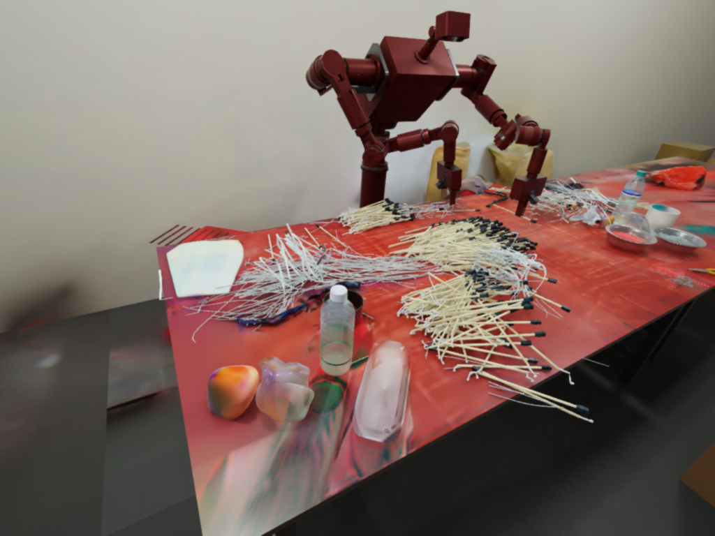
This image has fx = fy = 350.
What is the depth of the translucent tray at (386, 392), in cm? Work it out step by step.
Real size ≈ 9.1 cm
Edge pixels: (360, 384), (407, 396)
Size in pixels = √((407 - 360)² + (396 - 384)²) = 49 px
Distance = focal length × real size / size in pixels = 350 × 9.1 / 49 = 65.0 cm
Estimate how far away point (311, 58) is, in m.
1.718
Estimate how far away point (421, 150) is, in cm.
230.6
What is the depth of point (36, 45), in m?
1.258
